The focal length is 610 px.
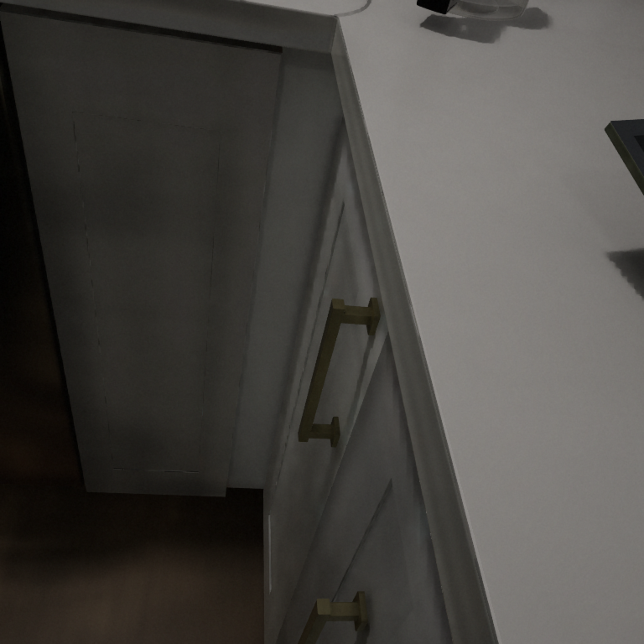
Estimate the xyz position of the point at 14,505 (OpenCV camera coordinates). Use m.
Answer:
(-0.548, 0.327, 1.092)

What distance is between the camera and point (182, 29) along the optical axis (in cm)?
49.2

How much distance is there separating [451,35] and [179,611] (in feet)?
3.10

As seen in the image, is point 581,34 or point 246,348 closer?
point 581,34

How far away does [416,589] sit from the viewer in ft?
0.98

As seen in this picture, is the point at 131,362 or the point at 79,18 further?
the point at 131,362

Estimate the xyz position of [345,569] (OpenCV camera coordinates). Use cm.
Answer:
(1.7, 17.9, 44.3)

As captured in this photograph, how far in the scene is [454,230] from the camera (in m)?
0.30

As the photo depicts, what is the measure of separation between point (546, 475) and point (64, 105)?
20.31 inches

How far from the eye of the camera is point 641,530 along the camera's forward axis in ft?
0.65

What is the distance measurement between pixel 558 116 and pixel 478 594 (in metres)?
0.35

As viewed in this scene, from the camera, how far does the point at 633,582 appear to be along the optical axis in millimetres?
185

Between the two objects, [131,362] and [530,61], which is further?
[131,362]

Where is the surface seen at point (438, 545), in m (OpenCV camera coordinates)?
(0.040, 0.076, 0.209)

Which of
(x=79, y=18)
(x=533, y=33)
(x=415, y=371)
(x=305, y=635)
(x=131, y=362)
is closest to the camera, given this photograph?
(x=415, y=371)

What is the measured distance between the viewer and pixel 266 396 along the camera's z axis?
0.89 metres

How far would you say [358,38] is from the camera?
1.522 feet

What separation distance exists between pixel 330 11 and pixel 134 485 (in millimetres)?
789

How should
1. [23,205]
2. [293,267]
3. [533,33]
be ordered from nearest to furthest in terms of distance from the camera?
[533,33]
[23,205]
[293,267]

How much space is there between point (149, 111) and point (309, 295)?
0.26 meters

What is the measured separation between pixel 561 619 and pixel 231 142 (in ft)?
1.65

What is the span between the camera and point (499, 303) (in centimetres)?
26.8

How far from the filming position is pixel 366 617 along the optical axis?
376 mm
